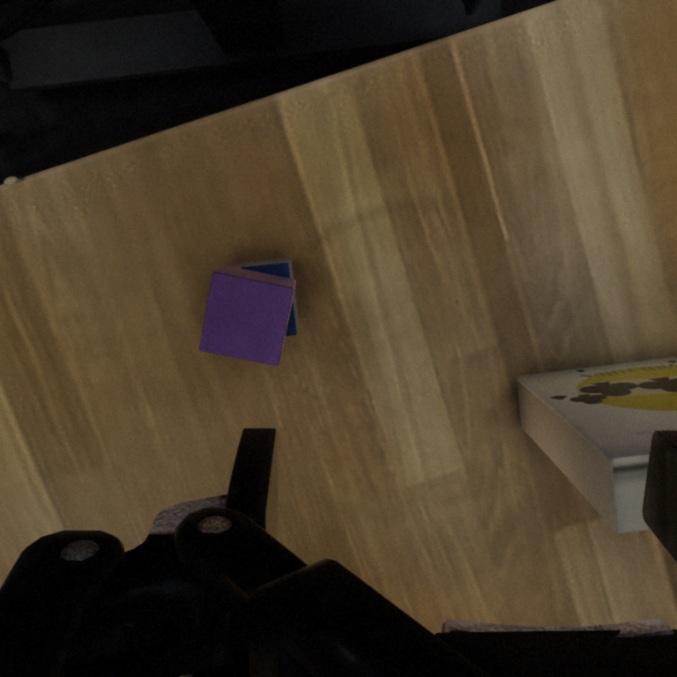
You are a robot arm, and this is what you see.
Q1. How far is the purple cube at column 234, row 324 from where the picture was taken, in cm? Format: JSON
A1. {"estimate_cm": 23.0}

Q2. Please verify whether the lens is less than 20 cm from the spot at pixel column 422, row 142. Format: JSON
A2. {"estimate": false}

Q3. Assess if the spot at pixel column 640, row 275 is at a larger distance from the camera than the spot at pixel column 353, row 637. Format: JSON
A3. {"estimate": true}

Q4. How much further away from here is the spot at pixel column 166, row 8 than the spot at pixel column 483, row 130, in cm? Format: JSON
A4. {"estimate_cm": 68.0}

